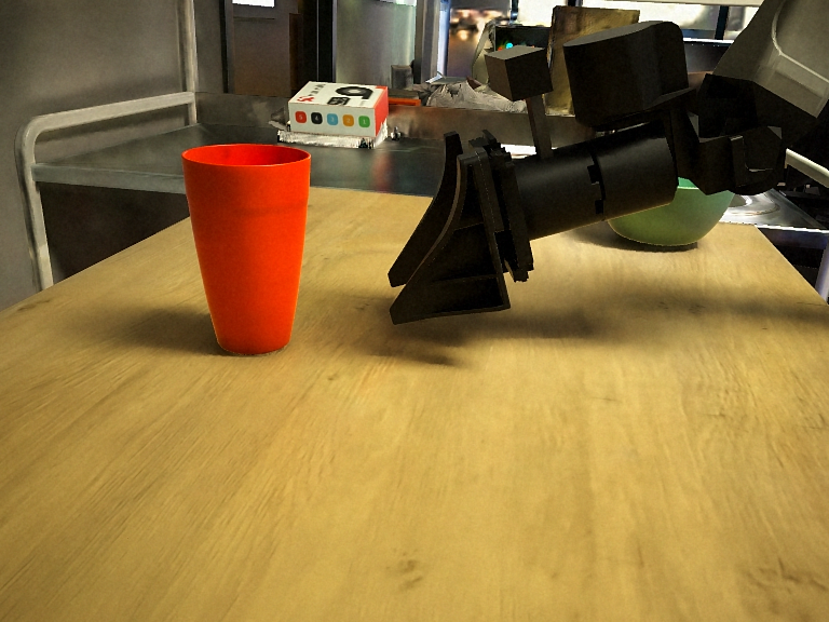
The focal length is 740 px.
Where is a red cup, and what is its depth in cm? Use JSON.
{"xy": [241, 233], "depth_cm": 45.9}
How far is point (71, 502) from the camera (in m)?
0.348
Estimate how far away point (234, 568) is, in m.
0.311
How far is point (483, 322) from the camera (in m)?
0.578
